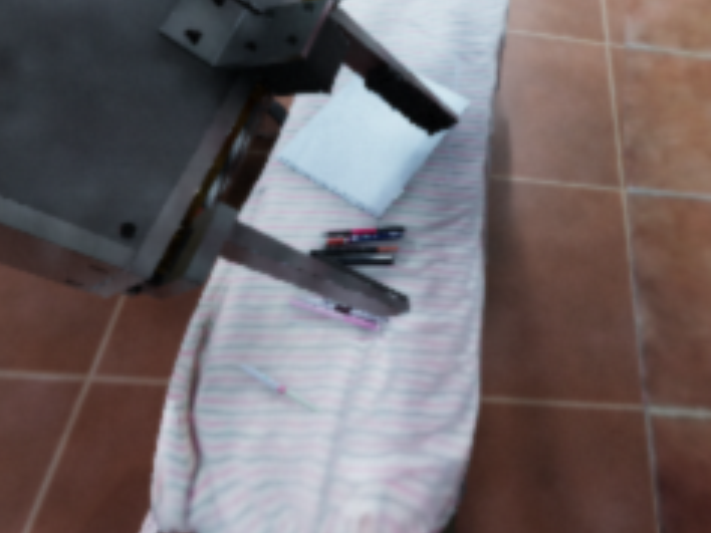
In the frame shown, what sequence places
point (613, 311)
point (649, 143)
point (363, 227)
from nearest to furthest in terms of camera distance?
point (363, 227), point (613, 311), point (649, 143)

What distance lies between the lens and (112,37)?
169 millimetres

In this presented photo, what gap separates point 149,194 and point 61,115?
28mm

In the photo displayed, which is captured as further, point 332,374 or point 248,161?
point 248,161

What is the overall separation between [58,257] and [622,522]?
48.27 inches

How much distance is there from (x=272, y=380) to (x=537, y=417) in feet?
2.168

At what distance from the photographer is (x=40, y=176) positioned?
15.7cm

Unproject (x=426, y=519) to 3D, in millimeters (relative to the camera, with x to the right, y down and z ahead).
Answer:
(97, 300, 672)

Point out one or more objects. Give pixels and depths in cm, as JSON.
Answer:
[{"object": "striped sheet", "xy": [378, 498], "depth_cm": 69.6}]

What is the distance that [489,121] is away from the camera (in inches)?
37.10

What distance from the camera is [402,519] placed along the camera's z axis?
676 mm

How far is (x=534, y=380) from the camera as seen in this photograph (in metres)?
1.194

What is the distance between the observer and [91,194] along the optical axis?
16.2 cm

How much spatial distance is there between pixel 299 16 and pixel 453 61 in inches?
36.40

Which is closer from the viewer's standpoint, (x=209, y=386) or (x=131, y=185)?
(x=131, y=185)

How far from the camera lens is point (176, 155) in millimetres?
174

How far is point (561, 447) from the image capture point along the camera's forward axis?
3.716 feet

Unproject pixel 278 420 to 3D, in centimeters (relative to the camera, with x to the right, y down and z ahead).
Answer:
(-8.3, 19.6, 77.9)
